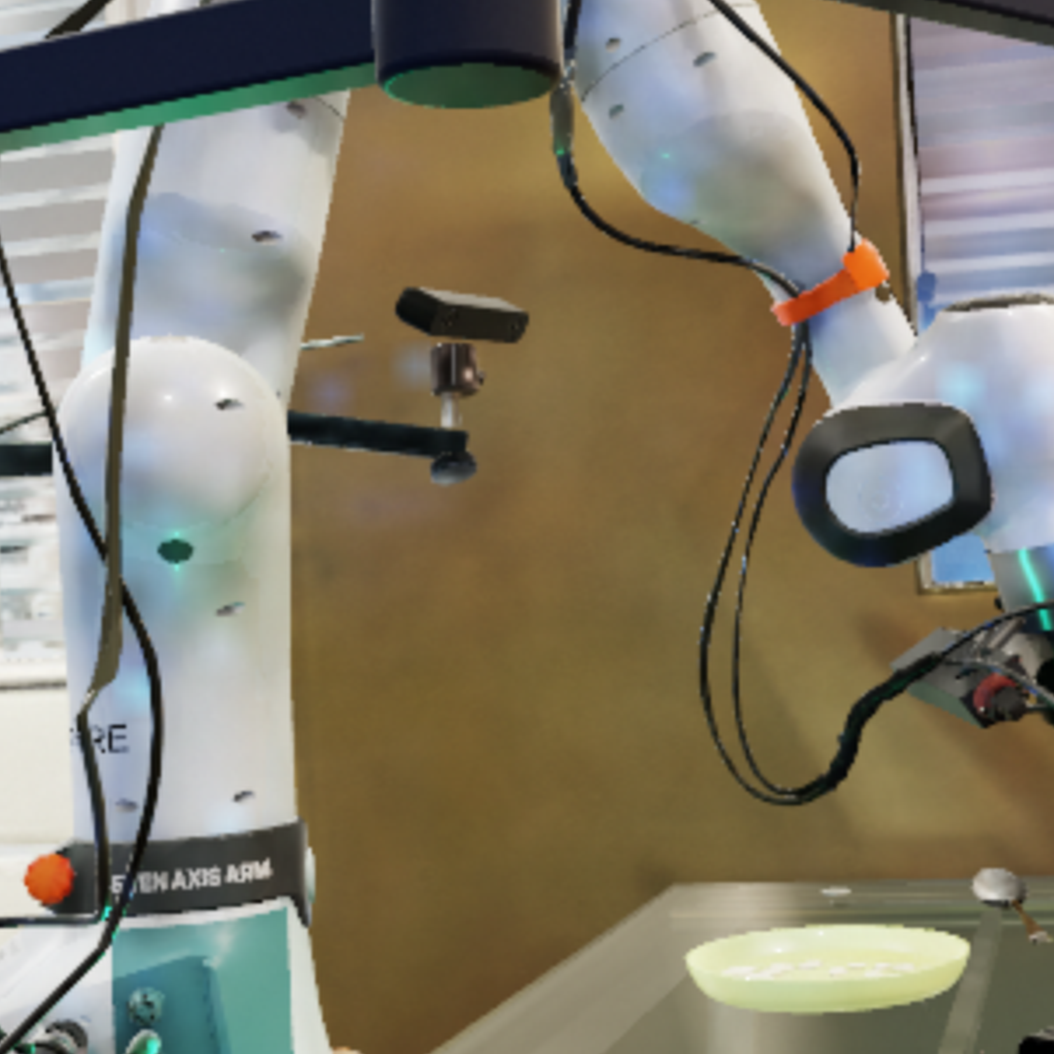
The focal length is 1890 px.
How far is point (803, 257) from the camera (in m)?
1.099
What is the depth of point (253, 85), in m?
0.501
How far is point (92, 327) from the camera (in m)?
1.007
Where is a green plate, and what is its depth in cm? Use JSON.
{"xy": [852, 943], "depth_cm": 131.6}
